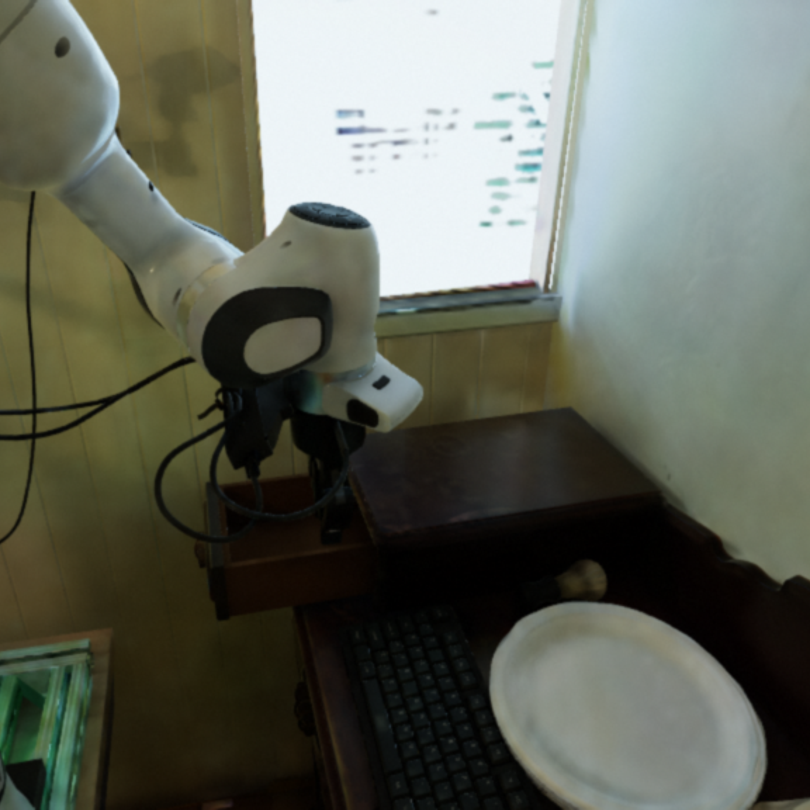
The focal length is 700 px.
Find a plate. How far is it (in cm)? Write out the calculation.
Location: (603, 679)
Endpoints: (492, 705), (750, 705)
Apparent size = 750 - 492 = 258 px
Physical size ≈ 25.4 cm
Distance from the camera = focal length · physical size / apparent size = 700 · 25.4 / 258 = 68.9 cm
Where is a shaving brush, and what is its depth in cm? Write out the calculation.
Location: (592, 575)
Endpoints: (514, 591), (606, 577)
Apparent size = √((606 - 514)² + (591 - 577)²) = 93 px
Physical size ≈ 11.0 cm
Distance from the camera = focal length · physical size / apparent size = 700 · 11.0 / 93 = 82.8 cm
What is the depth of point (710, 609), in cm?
79.8
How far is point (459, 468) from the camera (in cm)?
92.5
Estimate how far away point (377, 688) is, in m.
0.74
